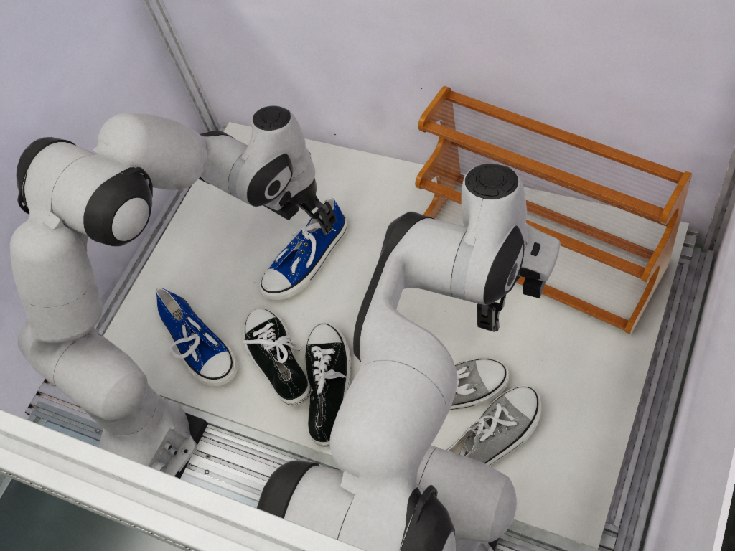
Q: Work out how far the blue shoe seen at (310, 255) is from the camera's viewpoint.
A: around 1.85 metres
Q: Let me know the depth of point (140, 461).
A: around 1.60 metres
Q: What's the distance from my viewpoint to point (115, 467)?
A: around 0.63 metres
